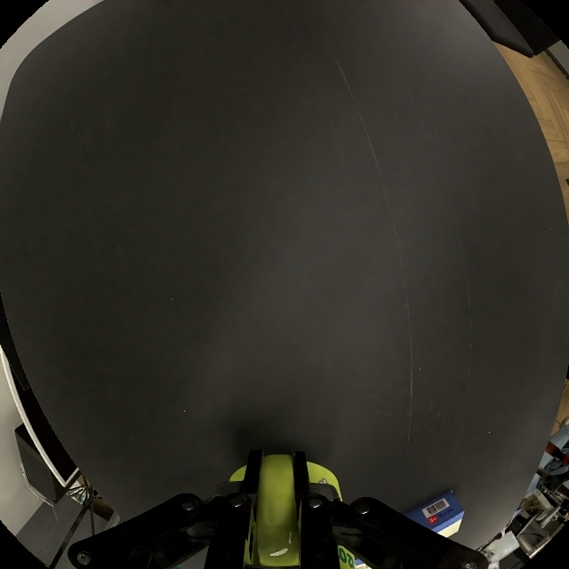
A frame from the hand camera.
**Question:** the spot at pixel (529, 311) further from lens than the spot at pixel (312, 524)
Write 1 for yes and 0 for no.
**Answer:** 1

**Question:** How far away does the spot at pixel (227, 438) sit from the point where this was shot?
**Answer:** around 17.7 centimetres

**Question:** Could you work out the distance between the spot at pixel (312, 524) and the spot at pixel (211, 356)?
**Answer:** around 12.9 centimetres

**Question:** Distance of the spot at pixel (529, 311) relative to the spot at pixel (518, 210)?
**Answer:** around 11.0 centimetres

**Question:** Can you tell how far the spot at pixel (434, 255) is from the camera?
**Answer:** around 17.2 centimetres

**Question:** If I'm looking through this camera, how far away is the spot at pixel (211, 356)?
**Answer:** around 17.0 centimetres

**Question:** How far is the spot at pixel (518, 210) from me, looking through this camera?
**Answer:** around 17.4 centimetres

